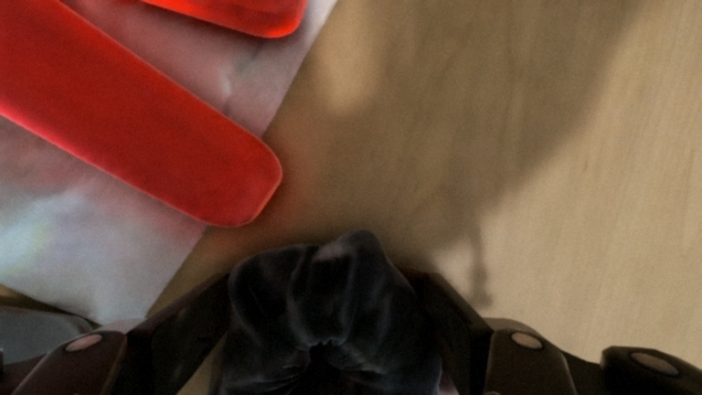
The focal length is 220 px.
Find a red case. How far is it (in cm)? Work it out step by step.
Pixel: (67, 65)
Endpoints: (90, 164), (156, 68)
Size in pixels = sqrt((156 - 90)^2 + (164 - 68)^2) = 116 px
Actual size ≈ 3.6 cm
Depth = focal length * actual size / size in pixels = 220 * 3.6 / 116 = 6.8 cm
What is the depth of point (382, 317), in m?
0.072
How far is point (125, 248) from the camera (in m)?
0.091
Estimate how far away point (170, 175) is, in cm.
7.1
